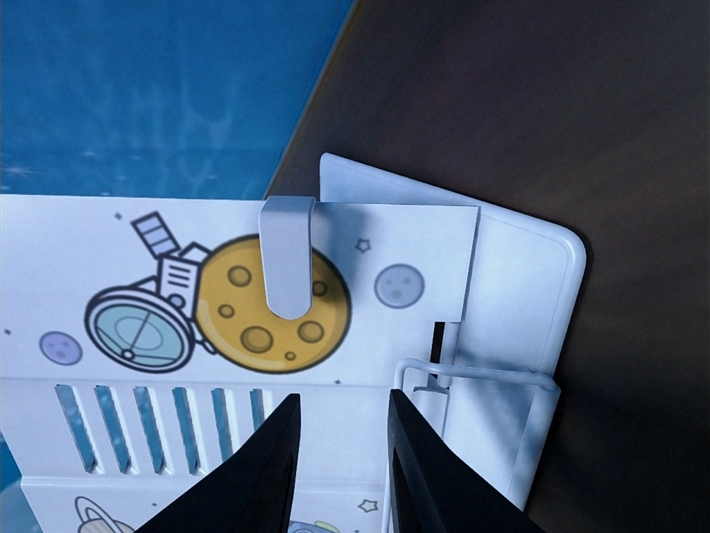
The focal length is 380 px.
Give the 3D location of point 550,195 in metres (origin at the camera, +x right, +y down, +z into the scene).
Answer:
(0.056, -0.020, 0.110)

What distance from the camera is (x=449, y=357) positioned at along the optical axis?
14.9cm

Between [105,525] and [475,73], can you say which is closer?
[475,73]

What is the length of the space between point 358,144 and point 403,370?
0.392 ft

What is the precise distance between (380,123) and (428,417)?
0.13 meters

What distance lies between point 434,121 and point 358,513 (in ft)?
0.59

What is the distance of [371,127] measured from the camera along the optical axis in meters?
0.18

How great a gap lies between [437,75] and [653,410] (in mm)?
124

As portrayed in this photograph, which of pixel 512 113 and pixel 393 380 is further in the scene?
pixel 393 380

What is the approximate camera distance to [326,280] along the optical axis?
0.14 meters

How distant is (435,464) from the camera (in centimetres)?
6.8

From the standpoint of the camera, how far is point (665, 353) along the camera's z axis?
0.300ft

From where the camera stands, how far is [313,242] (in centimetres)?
13.0

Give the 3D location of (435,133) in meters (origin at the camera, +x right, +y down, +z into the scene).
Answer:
(0.031, -0.051, 0.148)

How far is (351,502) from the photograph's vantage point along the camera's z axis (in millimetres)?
182

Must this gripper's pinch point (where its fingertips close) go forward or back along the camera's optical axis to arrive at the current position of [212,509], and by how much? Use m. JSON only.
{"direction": "back", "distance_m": 0.052}

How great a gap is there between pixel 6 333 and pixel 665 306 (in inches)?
8.29

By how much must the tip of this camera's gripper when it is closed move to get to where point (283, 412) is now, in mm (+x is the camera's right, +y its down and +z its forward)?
(-14, -5, -16)

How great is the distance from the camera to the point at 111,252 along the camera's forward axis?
13.1 centimetres

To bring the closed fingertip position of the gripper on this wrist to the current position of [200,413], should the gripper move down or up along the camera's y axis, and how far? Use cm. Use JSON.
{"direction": "down", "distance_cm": 2.2}

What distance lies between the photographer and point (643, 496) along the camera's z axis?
101 millimetres

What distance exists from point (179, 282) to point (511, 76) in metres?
0.13

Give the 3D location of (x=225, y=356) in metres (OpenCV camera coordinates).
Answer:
(-0.050, 0.035, 0.148)

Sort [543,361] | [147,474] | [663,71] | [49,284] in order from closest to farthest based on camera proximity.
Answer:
[663,71]
[543,361]
[49,284]
[147,474]

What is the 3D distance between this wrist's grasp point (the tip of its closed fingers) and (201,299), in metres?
0.07

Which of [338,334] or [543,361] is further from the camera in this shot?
[338,334]

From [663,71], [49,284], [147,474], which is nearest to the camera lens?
[663,71]
